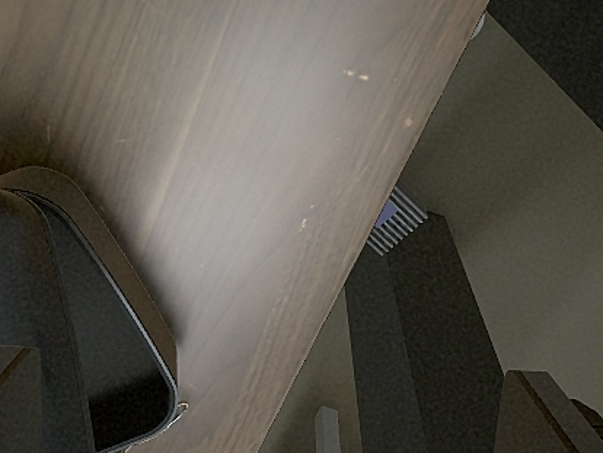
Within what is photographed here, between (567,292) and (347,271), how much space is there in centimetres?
114.4

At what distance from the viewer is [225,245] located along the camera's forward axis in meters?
0.43

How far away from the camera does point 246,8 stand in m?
0.37

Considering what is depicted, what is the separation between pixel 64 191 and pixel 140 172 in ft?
0.13

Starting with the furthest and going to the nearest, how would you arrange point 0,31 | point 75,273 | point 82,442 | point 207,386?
point 207,386 → point 75,273 → point 0,31 → point 82,442

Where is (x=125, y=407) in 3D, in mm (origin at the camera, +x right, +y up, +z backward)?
(-99, -102, -447)

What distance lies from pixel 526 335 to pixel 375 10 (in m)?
1.25

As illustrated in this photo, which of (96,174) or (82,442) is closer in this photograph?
(82,442)

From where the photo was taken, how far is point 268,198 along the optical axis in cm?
41.3

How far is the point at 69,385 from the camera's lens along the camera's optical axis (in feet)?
1.02

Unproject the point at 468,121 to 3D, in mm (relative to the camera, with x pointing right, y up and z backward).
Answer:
(278, 174, -1313)

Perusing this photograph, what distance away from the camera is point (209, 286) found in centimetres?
43.8

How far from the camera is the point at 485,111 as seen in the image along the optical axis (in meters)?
1.30

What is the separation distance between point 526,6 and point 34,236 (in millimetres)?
784

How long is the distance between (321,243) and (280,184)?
41 mm

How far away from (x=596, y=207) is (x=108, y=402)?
113.6cm

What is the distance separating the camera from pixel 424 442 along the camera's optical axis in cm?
82.2

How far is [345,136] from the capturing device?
39.8 cm

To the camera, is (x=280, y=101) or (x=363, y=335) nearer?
(x=280, y=101)

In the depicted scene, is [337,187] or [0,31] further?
[337,187]

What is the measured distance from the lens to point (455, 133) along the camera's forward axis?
1322 mm

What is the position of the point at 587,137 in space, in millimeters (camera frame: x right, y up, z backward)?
(484, 150, -1328)

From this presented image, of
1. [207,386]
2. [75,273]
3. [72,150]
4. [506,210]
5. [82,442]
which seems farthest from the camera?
[506,210]
